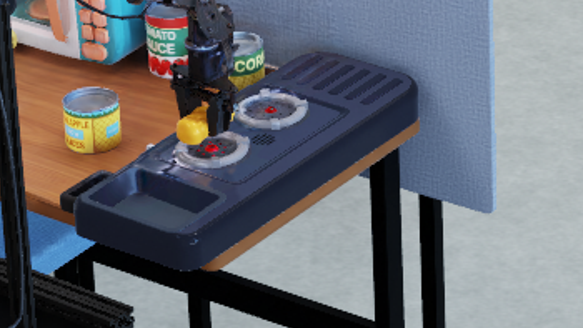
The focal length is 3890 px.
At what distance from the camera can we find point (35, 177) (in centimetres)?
455.1

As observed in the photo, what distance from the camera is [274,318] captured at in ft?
16.007

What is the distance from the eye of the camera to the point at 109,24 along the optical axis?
4.745 metres

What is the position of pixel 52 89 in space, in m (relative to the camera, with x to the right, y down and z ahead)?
(-0.292, -0.092, 4.752)

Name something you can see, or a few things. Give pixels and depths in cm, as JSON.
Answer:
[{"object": "dark toy stove", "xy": [235, 170], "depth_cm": 445.8}]

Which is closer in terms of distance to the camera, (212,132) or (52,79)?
(212,132)

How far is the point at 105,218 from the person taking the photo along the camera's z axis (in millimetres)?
4380

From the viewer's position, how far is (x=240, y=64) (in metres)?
4.692

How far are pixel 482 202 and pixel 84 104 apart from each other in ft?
1.622

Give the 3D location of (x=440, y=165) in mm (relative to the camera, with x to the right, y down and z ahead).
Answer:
(180, 2, 4694)

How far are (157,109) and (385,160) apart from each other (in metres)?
0.284

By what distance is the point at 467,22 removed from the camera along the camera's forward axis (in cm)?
457.6

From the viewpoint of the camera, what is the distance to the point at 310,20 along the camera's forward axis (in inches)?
185.90

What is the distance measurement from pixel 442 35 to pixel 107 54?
0.435 meters

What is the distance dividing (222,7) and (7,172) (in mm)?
395

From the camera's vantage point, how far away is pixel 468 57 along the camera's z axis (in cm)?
459.7

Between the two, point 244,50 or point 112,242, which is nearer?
point 112,242
